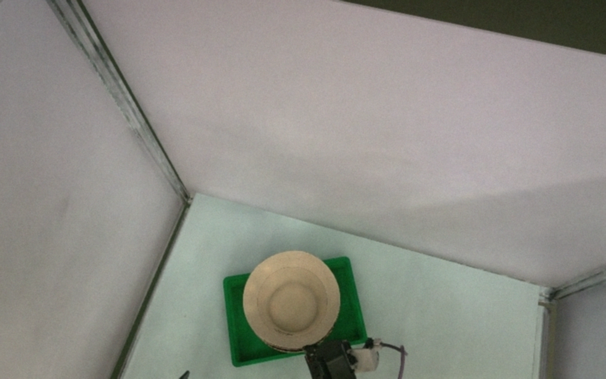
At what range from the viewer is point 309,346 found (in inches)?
44.99

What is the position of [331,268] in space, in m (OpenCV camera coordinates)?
(0.087, 0.241, 1.459)

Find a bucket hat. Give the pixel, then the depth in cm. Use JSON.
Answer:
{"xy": [293, 290], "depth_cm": 134.3}

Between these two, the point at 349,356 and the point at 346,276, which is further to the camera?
the point at 346,276

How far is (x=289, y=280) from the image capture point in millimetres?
1342

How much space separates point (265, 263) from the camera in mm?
1257

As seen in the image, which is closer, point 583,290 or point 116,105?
point 116,105

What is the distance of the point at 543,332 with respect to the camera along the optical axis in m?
1.398

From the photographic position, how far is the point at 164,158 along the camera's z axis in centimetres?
131.3

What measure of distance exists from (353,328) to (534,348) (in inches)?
20.58

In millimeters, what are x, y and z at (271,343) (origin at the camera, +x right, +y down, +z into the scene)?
(-76, 373, 1167)

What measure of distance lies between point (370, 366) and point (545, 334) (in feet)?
2.123

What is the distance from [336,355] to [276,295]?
0.431m

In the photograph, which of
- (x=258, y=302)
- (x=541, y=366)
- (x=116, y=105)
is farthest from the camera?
(x=541, y=366)

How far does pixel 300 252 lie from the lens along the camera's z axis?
1.264 metres

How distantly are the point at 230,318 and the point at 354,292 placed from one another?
14.12 inches

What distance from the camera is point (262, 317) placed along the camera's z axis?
124.7cm

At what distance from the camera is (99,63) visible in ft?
2.923
